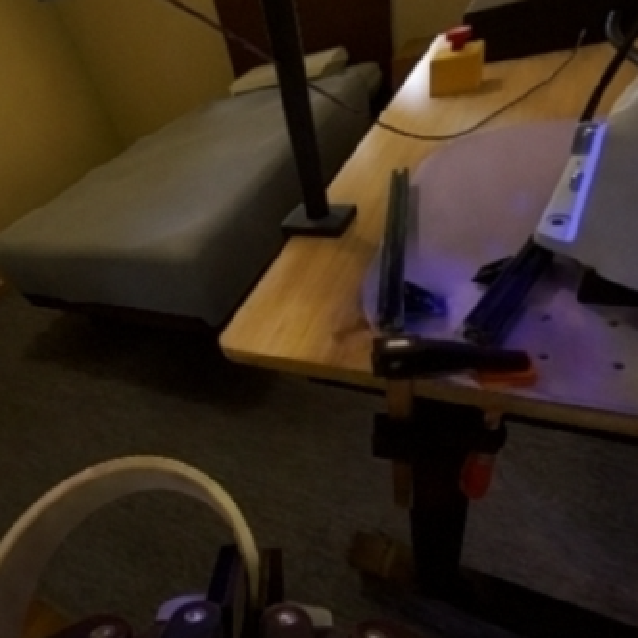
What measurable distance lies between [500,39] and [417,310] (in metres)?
0.759

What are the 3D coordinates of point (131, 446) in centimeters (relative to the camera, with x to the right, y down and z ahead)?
(-66.6, 44.2, 125.1)

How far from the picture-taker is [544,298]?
0.330 meters

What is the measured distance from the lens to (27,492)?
117.1 centimetres

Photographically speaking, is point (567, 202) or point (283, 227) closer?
point (567, 202)

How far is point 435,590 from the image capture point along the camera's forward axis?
0.768 metres

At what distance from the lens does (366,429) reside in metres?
1.174

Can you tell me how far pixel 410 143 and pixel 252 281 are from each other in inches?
33.73

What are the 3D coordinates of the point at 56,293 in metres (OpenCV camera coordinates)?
(-1.070, -0.095, 1.455)

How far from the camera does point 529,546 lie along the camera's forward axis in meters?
0.894

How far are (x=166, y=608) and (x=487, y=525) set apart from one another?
3.355 feet

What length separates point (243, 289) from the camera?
4.392ft

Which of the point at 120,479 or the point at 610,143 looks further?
the point at 610,143

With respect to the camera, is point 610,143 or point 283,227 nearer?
point 610,143

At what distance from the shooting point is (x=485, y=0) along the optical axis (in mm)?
875

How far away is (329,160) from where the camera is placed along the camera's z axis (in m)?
1.889

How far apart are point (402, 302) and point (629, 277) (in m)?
0.141
